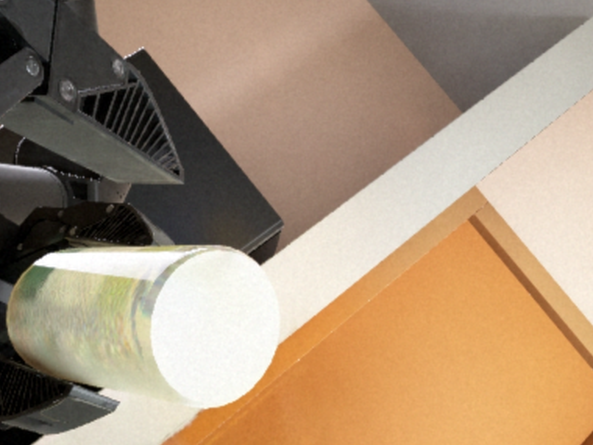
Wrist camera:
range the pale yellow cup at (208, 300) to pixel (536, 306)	114.0 cm
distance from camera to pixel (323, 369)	102.8 cm
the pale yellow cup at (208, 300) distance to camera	16.5 cm
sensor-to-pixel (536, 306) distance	112.1 cm
